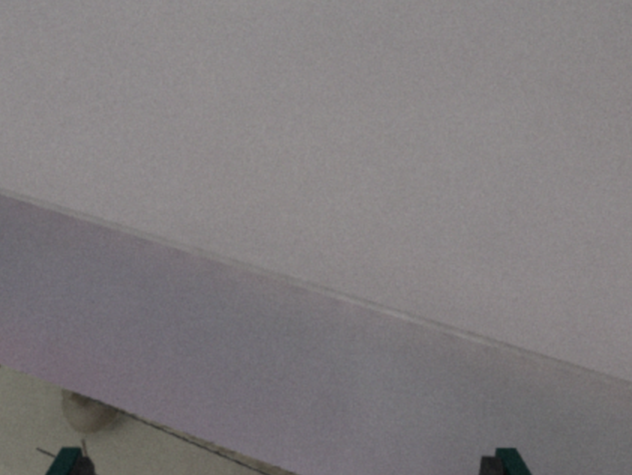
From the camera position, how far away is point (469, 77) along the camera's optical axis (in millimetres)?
413

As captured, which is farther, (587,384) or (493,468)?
(587,384)

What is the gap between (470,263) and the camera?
0.35 m

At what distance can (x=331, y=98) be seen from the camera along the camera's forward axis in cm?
40.2

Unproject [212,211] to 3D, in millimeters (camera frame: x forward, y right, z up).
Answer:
(358, -65, 16)

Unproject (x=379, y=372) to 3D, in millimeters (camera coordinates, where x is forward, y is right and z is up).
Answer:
(327, 36, -77)

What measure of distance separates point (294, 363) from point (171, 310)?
8.0 centimetres

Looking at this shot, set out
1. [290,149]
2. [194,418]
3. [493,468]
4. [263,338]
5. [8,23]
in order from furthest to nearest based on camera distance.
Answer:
1. [8,23]
2. [290,149]
3. [263,338]
4. [194,418]
5. [493,468]

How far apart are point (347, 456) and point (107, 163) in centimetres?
23.6

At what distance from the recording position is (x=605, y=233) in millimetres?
359

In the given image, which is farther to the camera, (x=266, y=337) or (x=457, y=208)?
(x=457, y=208)

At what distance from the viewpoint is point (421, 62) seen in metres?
0.42

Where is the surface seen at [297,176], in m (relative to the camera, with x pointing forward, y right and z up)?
(0.371, -0.012, 0.039)

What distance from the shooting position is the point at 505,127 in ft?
1.29

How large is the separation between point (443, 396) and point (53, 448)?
2.991ft

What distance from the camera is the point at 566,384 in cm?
32.7

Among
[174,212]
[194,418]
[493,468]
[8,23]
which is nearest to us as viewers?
[493,468]

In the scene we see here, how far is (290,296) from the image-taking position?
346mm

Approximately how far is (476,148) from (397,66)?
8.5cm

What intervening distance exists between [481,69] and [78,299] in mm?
313

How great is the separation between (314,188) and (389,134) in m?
0.07

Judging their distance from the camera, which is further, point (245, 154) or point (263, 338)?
point (245, 154)

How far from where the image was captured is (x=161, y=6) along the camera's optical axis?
1.438 feet
